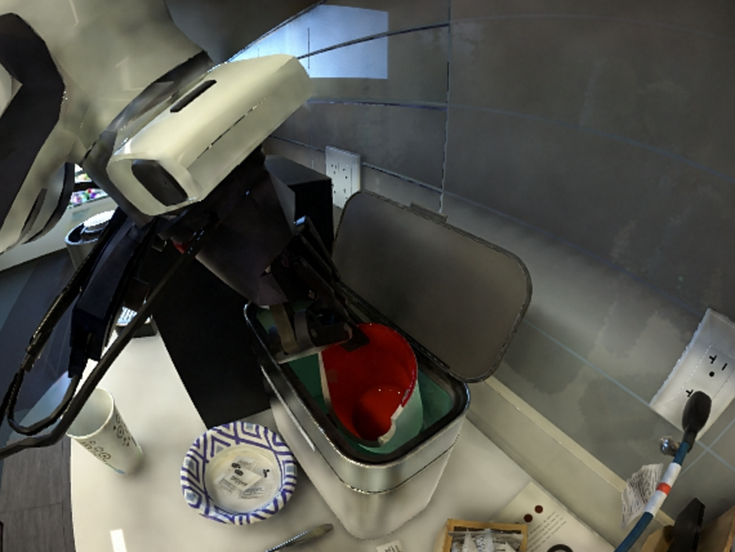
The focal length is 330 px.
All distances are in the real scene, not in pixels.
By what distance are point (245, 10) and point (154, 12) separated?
1.776 ft

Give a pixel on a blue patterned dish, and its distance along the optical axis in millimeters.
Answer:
(228,444), 394 millimeters

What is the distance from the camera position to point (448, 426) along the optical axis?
221 mm

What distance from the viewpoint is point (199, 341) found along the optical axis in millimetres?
357

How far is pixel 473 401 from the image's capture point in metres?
0.437

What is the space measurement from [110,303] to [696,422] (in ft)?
1.300

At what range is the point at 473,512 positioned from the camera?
1.084 ft

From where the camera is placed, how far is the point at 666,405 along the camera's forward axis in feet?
0.659

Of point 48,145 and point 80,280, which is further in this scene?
point 80,280

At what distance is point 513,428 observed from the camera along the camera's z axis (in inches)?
14.90

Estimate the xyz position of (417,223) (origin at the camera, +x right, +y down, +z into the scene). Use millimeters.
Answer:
(45, -47, 298)

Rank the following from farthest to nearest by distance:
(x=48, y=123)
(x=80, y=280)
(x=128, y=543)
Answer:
(x=128, y=543)
(x=80, y=280)
(x=48, y=123)

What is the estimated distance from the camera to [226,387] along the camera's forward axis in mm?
408

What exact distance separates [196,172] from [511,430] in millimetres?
448

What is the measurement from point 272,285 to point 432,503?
354mm

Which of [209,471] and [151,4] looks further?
[209,471]

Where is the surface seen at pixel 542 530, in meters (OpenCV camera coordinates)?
(0.217, 0.316, 0.290)

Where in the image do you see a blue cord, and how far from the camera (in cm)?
(671, 446), 14.8 cm

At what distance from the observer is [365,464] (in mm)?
195
